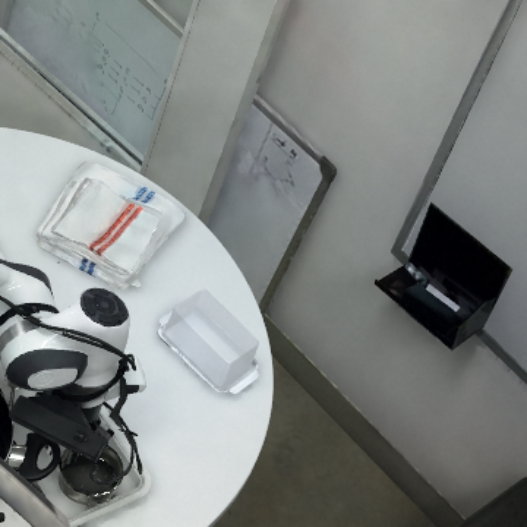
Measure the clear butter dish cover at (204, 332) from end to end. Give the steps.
Physical span ≈ 15.9 cm
Opposite edges: (177, 305), (245, 373)
Span in pixels = √((245 − 177)² + (373 − 305)²) = 96 px
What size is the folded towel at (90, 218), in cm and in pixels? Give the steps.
Physical span ≈ 17.0 cm
Opposite edges: (58, 202), (146, 246)
Span in pixels = √((146 − 58)² + (246 − 202)²) = 98 px
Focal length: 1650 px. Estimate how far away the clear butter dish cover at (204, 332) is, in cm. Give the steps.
Depth = focal length × physical span ÷ span in pixels = 1650 × 15.9 ÷ 96 = 273.3 cm
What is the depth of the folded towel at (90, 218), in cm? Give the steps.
Depth = focal length × physical span ÷ span in pixels = 1650 × 17.0 ÷ 98 = 286.2 cm
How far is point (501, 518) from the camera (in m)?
3.068
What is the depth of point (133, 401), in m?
2.609
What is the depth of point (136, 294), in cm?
274.4
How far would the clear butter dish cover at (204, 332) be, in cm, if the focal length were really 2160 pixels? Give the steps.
Depth = focal length × physical span ÷ span in pixels = 2160 × 15.9 ÷ 96 = 357.8 cm
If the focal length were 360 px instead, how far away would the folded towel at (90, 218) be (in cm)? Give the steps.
Depth = focal length × physical span ÷ span in pixels = 360 × 17.0 ÷ 98 = 62.4 cm
